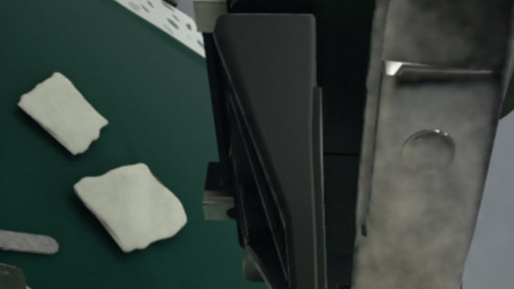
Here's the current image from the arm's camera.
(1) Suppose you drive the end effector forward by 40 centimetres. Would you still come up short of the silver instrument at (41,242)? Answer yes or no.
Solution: No
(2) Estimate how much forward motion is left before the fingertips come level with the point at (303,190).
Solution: Roughly 2.3 centimetres.
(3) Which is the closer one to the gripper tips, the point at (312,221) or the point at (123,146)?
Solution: The point at (312,221) is nearer.
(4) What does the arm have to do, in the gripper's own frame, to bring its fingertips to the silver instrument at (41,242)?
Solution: Move the gripper 12.0 centimetres to the left, 12.9 centimetres down and 19.7 centimetres forward.
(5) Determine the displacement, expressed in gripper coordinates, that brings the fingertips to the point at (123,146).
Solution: The TCP reaches the point at (123,146) after a tool-frame translation of 11.4 centimetres to the left, 14.4 centimetres down and 33.3 centimetres forward.
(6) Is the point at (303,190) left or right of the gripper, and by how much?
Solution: 0.1 centimetres to the right, roughly.
